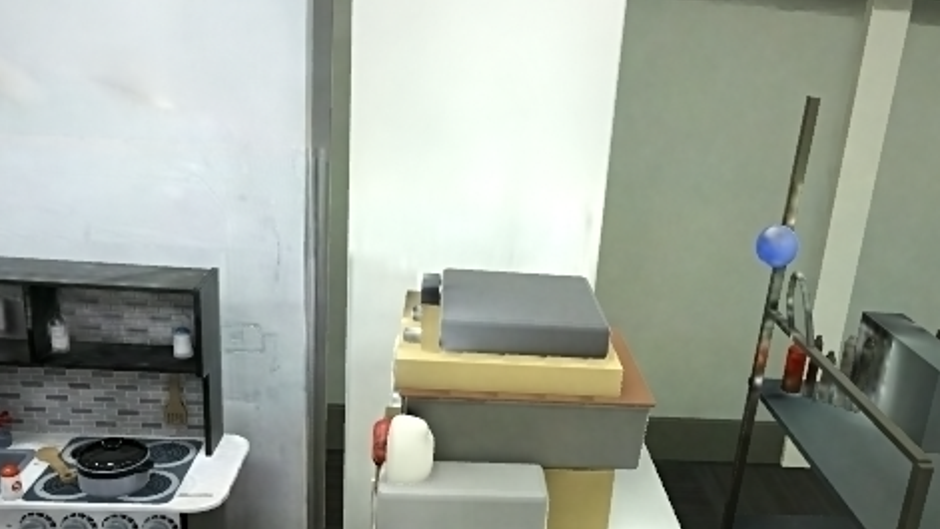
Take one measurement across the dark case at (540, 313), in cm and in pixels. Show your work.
Actual span ≈ 22.4 cm
Edge pixels: (441, 309), (606, 317)
Span in pixels = sqrt((606 - 441)^2 + (317 - 309)^2) = 165 px
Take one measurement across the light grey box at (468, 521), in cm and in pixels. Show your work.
Actual span ≈ 21.7 cm
Edge pixels: (375, 519), (546, 524)
Span in pixels = sqrt((546 - 375)^2 + (524 - 519)^2) = 171 px
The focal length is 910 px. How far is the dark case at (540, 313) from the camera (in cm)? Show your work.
Distance from the camera = focal length * actual span / span in pixels = 910 * 22.4 / 165 = 123.5 cm
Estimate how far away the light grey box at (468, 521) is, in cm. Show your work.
Distance from the camera = focal length * actual span / span in pixels = 910 * 21.7 / 171 = 115.5 cm
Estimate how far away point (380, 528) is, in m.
1.148
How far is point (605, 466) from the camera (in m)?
1.267
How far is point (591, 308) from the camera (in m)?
1.282
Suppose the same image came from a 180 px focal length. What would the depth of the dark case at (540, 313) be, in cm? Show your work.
Distance from the camera = focal length * actual span / span in pixels = 180 * 22.4 / 165 = 24.4 cm
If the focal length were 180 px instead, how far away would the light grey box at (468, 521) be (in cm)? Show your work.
Distance from the camera = focal length * actual span / span in pixels = 180 * 21.7 / 171 = 22.8 cm
